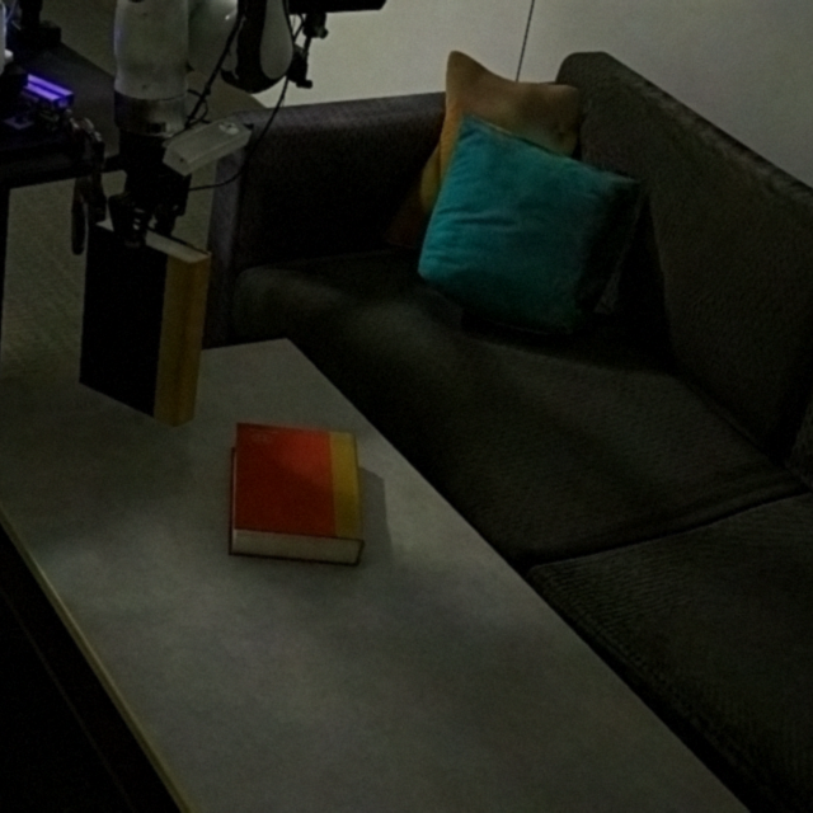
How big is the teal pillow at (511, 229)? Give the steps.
Real size: about 30.6 cm
Endpoints: (437, 200), (613, 270)
Size in the image = sqrt((613 - 437)^2 + (270 - 200)^2) = 189 px
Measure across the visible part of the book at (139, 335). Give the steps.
Real size: about 24.6 cm
Endpoints: (132, 407), (151, 227)
Size in the image = sqrt((151 - 132)^2 + (407 - 227)^2) = 181 px
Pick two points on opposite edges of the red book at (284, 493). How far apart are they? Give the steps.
Real size: about 17.4 cm
Endpoints: (229, 488), (361, 500)
Size in the image = sqrt((361 - 229)^2 + (500 - 488)^2) = 133 px
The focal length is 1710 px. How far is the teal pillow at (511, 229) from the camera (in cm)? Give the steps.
Depth = focal length * real size / size in the image = 1710 * 30.6 / 189 = 276.9 cm
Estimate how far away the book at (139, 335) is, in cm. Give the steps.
Depth = focal length * real size / size in the image = 1710 * 24.6 / 181 = 232.4 cm
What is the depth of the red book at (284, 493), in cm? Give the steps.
Depth = focal length * real size / size in the image = 1710 * 17.4 / 133 = 223.7 cm
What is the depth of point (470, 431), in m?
2.474
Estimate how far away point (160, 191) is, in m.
2.133
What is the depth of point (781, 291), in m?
2.519
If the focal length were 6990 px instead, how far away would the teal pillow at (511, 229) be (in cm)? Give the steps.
Depth = focal length * real size / size in the image = 6990 * 30.6 / 189 = 1131.7 cm
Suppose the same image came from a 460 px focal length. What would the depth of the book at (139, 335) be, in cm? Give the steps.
Depth = focal length * real size / size in the image = 460 * 24.6 / 181 = 62.5 cm
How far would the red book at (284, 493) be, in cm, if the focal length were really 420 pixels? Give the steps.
Depth = focal length * real size / size in the image = 420 * 17.4 / 133 = 54.9 cm
